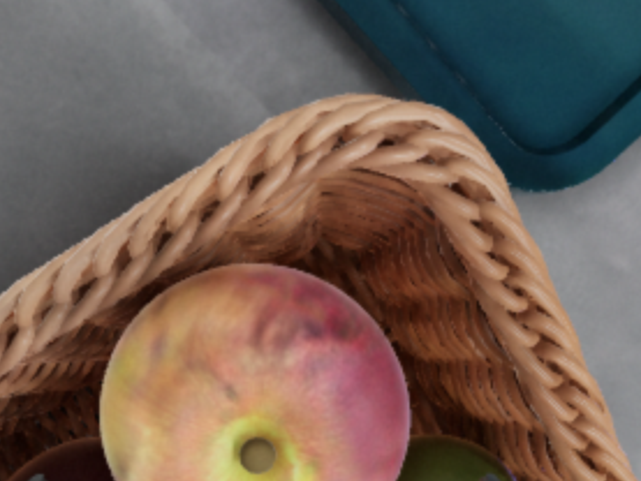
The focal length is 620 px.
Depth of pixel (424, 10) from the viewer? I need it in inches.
7.1in

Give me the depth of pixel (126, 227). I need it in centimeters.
12.4cm

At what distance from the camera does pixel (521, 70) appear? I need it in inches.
7.3in

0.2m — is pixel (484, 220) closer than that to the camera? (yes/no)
Yes

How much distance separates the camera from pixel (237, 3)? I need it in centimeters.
18.0cm

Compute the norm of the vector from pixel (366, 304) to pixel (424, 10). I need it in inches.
3.2in

